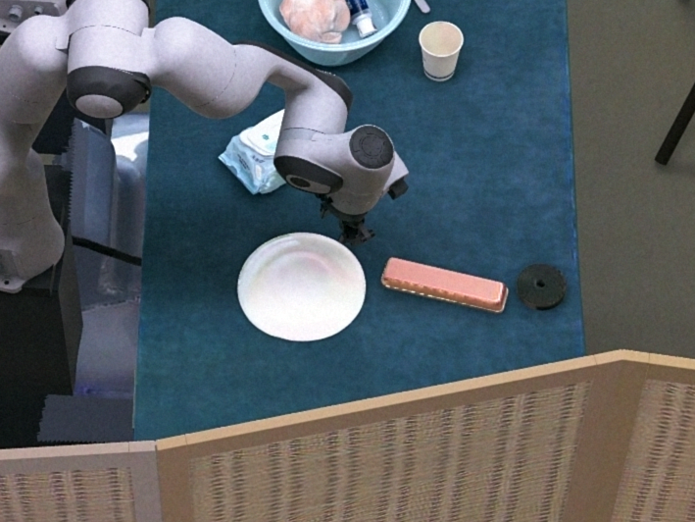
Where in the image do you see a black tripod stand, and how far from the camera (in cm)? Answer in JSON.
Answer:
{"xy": [682, 125], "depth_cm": 553.7}

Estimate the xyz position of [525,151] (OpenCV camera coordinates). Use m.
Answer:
(0.299, -0.183, 4.678)

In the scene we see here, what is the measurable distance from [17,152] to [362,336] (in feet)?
2.137

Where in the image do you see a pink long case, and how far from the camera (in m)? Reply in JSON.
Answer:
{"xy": [403, 273], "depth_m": 4.515}

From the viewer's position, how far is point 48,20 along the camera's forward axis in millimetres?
4019

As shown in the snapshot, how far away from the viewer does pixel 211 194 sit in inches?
182.02

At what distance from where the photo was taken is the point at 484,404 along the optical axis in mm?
3396

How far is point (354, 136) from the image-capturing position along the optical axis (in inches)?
164.62

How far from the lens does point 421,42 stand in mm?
4718

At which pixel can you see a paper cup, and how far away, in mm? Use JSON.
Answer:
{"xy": [441, 44], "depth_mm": 4758}

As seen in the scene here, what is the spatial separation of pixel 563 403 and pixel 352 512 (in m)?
0.318

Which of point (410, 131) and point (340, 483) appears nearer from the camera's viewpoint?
point (340, 483)

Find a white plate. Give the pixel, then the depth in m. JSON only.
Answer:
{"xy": [287, 267], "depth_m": 4.527}

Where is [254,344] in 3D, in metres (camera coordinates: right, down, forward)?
(-0.149, 0.134, 4.468)

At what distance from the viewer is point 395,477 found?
11.481 feet

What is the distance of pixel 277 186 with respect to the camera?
4614 millimetres

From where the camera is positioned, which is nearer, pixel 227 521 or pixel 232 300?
pixel 227 521

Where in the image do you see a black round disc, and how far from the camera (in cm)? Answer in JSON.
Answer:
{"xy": [547, 295], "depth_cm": 450.4}

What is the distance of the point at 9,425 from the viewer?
16.462ft

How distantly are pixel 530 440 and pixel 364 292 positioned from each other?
1.055 m

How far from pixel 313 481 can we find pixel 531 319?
43.68 inches
